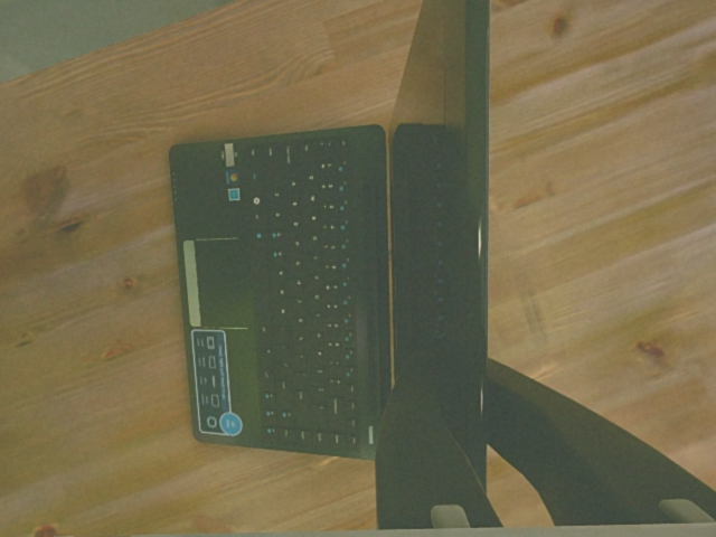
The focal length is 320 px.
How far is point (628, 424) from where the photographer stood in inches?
14.39

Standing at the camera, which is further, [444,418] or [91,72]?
[91,72]

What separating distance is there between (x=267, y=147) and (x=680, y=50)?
0.427 metres

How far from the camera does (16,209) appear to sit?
0.307 metres

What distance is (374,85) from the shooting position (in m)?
0.315

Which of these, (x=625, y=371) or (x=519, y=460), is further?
(x=625, y=371)

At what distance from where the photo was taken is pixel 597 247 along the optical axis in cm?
34.3

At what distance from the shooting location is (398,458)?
0.065 metres

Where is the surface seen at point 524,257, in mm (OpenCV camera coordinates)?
(176, -11, 340)

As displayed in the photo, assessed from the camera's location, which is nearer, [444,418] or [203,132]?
[444,418]

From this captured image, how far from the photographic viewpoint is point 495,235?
336mm

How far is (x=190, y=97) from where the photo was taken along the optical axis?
1.005 ft

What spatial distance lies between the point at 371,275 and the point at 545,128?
0.789 ft

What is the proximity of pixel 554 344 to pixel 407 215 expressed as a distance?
0.278 metres

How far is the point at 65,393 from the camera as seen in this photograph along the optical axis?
0.326m

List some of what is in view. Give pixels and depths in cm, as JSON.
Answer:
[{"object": "black laptop", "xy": [324, 309], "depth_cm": 28.6}]

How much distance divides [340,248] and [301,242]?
0.036 meters

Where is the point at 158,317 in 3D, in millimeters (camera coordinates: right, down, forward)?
(-201, 49, 324)
